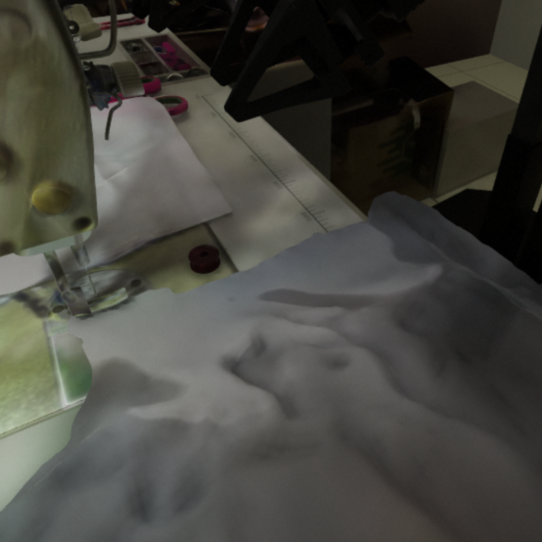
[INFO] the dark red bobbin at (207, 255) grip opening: 1.9 centimeters
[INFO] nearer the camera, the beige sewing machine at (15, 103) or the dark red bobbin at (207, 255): The beige sewing machine
